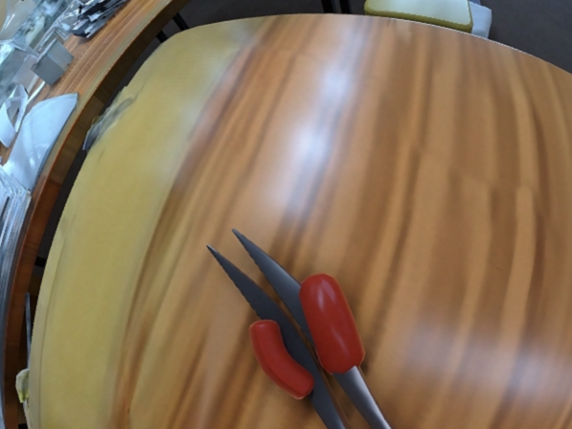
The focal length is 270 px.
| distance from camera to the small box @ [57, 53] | 24cm |
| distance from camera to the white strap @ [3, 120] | 26cm |
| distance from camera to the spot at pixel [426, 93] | 9cm |
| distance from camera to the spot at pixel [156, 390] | 8cm |
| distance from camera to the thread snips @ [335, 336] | 6cm |
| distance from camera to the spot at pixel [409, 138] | 8cm |
